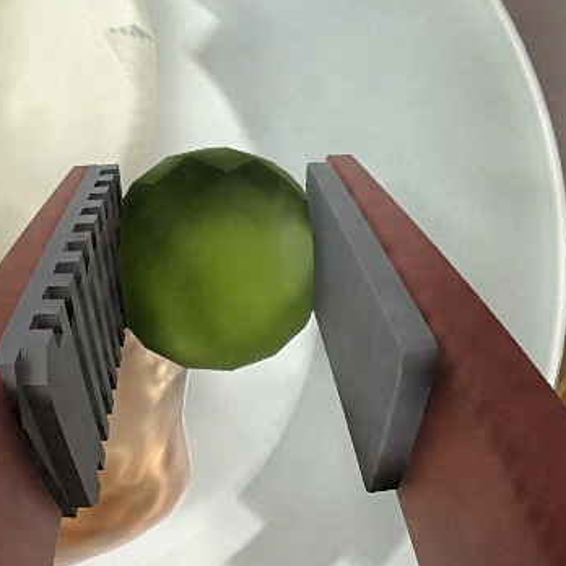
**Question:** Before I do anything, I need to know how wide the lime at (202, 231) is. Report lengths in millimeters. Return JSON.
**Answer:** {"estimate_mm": 25}

